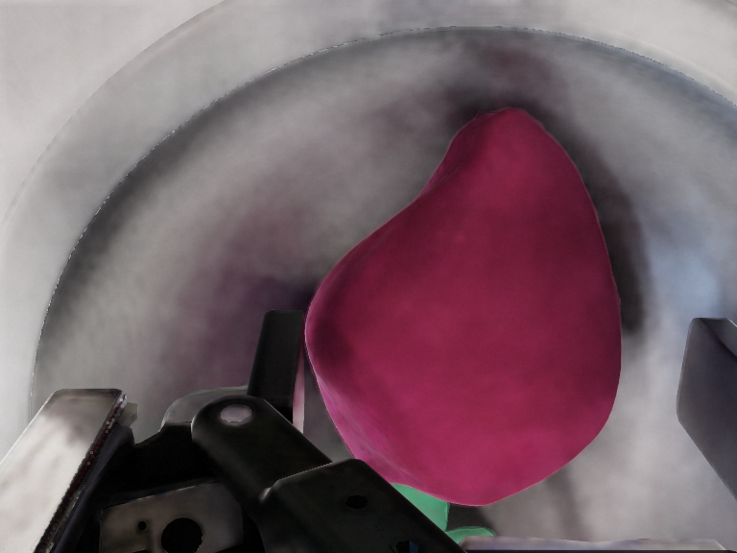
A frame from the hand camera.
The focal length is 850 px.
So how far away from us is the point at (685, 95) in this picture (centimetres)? 13.6
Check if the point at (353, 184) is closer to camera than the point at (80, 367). No
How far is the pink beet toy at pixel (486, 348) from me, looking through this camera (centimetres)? 15.6
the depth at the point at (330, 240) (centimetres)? 19.3
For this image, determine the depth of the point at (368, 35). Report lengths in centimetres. 12.1
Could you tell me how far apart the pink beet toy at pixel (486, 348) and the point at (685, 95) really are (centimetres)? 5.5
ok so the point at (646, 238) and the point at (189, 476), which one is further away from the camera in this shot point at (646, 238)
